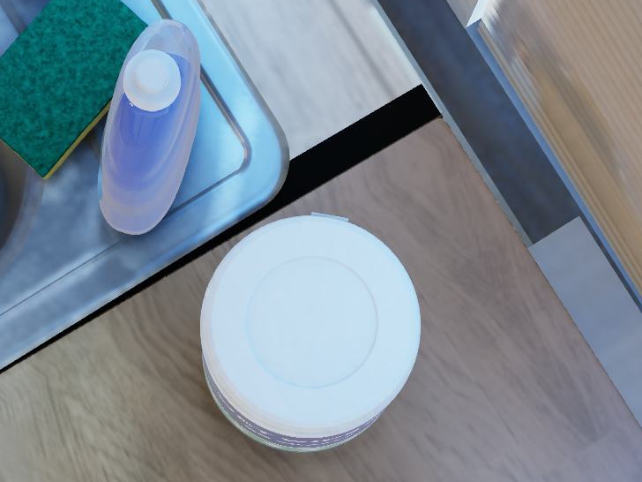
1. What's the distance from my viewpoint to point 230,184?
1.90m
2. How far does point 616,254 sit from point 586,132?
0.15m
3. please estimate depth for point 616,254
1.98m
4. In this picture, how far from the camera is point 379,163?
1.91m
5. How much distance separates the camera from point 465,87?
2.12m
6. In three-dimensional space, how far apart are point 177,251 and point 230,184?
0.04m
